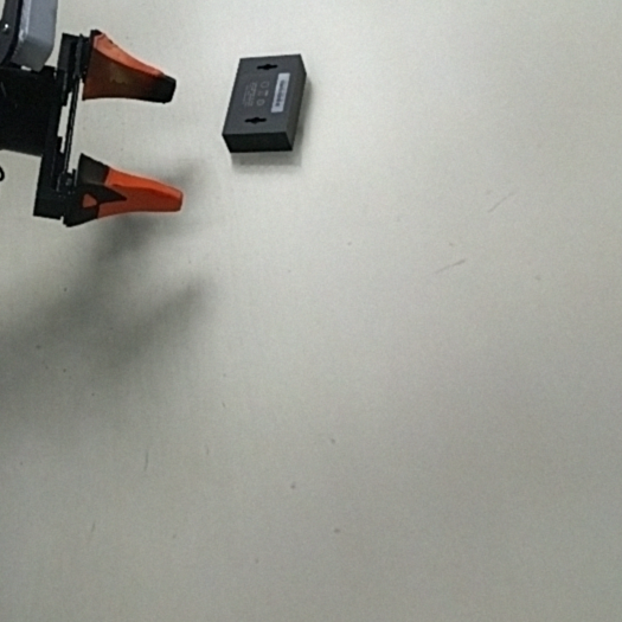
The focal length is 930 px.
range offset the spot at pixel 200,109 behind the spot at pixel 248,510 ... 185 millimeters
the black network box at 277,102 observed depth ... 712 millimeters
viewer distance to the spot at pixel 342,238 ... 662 millimeters
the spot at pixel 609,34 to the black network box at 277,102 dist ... 257 millimeters
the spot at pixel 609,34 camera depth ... 706 millimeters
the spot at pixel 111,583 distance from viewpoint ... 569 millimeters
